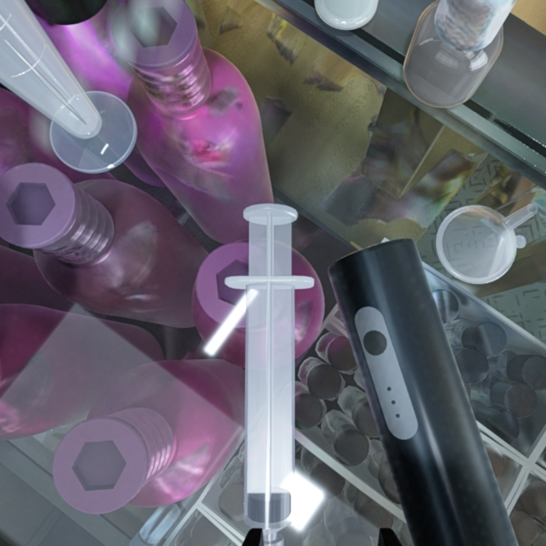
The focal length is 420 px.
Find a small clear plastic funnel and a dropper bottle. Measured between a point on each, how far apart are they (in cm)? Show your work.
Small clear plastic funnel: at (462, 244), depth ≈ 14.4 cm
Dropper bottle: at (460, 77), depth ≈ 14.1 cm
Gap in the image plane ≈ 5.6 cm
Depth gap = 14.4 − 14.1 = 0.3 cm
Distance = √(gap in the image plane² + depth gap²) = √(5.6² + 0.3²) = 5.6 cm
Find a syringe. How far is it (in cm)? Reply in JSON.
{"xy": [270, 254], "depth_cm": 13.7}
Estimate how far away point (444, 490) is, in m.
0.116
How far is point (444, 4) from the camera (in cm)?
12.7
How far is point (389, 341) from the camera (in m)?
0.121
